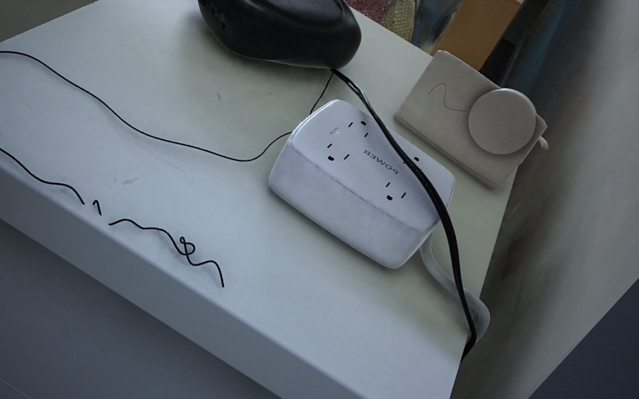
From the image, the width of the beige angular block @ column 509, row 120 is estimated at 7.1 cm.
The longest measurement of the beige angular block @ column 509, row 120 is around 10.8 cm.
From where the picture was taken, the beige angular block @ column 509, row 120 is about 59.6 cm away.
